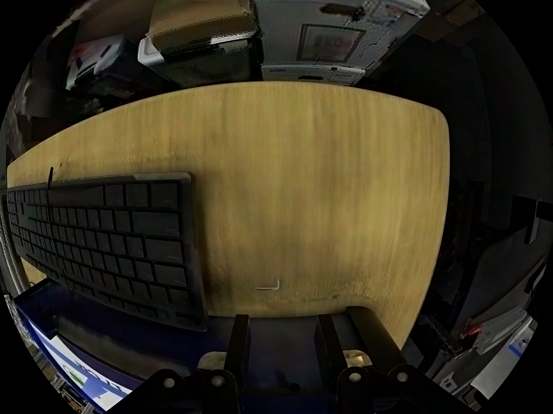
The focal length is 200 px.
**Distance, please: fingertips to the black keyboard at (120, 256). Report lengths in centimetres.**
That's about 13.2 cm.

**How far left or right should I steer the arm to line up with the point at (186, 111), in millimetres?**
73 mm left, more or less.

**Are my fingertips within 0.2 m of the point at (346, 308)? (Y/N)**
Y.

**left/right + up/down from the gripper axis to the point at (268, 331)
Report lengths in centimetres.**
To line the gripper up with the point at (268, 331) in its own frame, it should move 1.1 cm left and 4.7 cm down.

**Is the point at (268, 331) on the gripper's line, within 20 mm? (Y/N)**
N.

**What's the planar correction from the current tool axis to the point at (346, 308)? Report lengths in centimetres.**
The in-plane displacement from the gripper axis to the point at (346, 308) amounts to 6.2 cm right and 4.1 cm down.

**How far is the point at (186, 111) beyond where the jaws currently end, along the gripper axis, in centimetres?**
Estimated 5.9 cm.

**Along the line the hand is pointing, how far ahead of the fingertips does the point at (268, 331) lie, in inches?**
1.6 in.

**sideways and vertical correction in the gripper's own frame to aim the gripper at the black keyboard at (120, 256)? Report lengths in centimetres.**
It's 12.7 cm left and 2.2 cm up in the gripper's frame.

